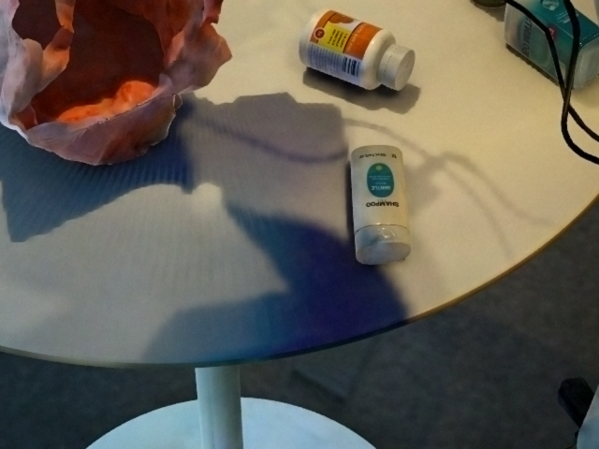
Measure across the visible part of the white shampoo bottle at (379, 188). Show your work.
Real size ≈ 4.5 cm
Opposite edges: (351, 191), (405, 187)
Size in pixels = √((405 - 351)² + (191 - 187)²) = 54 px
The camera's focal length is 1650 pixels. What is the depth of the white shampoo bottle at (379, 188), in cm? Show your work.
Depth = focal length · real size / size in pixels = 1650 · 4.5 / 54 = 137.5 cm
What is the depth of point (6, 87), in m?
1.349
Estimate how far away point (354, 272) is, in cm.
135.5
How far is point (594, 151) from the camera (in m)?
1.448
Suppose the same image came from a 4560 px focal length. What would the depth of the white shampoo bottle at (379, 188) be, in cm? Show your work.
Depth = focal length · real size / size in pixels = 4560 · 4.5 / 54 = 380.0 cm
